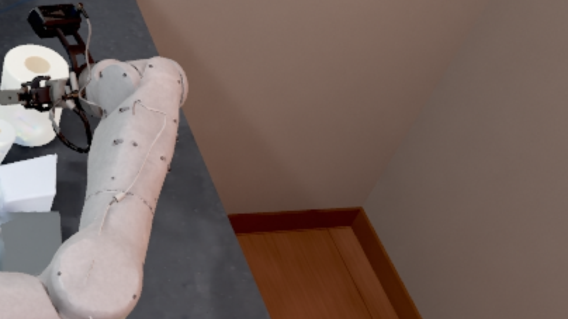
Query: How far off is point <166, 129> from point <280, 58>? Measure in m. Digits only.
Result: 1.30
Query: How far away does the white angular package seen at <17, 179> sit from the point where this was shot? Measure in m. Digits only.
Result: 1.42
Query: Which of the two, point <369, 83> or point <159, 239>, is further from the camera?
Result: point <369, 83>
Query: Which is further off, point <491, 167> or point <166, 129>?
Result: point <491, 167>
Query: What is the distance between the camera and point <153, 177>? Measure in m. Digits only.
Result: 1.13
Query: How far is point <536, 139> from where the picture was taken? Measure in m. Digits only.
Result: 2.44
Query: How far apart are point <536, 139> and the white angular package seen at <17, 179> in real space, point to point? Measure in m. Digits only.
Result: 1.45
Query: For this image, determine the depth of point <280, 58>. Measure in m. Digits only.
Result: 2.44
